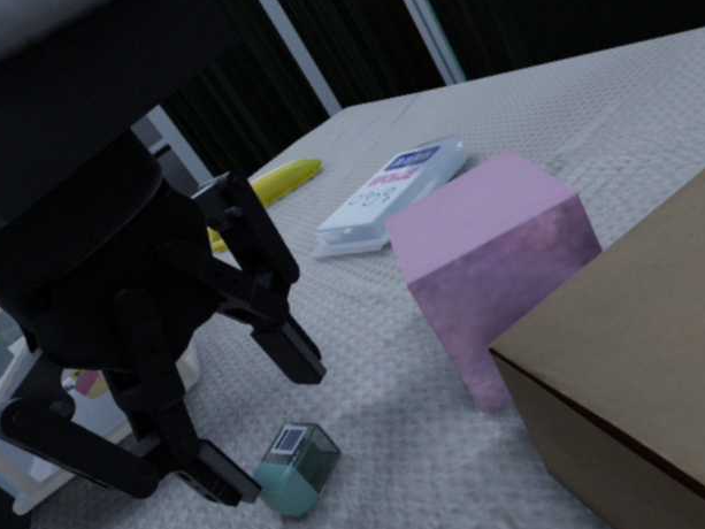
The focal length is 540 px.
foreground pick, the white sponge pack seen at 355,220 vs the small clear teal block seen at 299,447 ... The small clear teal block
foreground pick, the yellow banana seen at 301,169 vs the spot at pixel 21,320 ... The spot at pixel 21,320
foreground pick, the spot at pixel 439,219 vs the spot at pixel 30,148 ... The spot at pixel 30,148
